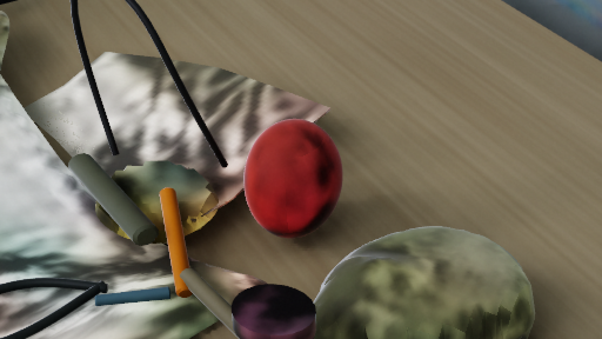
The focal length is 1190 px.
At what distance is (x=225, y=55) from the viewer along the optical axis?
0.826 meters

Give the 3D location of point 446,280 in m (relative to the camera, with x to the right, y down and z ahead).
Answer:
(0.066, 0.051, 0.545)

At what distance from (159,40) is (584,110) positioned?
11.54 inches

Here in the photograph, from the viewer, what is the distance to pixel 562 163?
69.9 cm

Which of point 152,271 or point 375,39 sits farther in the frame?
point 375,39

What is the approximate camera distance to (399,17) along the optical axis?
0.870m

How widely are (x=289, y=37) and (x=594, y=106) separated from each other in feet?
0.727

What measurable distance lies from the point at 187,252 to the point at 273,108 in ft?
0.404

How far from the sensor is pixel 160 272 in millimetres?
615

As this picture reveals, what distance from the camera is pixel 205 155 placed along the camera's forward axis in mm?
695

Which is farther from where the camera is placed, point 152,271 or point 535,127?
point 535,127

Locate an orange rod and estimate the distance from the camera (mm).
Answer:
(182,257), 604 mm

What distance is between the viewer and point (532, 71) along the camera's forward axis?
2.610 ft

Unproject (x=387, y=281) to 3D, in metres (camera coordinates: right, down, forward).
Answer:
(0.038, 0.050, 0.531)

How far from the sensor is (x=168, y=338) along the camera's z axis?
57.1 cm

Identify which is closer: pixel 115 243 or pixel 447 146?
pixel 115 243

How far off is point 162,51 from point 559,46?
0.335 m

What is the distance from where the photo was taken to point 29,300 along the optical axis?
1.962 ft

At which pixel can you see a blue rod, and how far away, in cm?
(147, 296), 59.4 cm
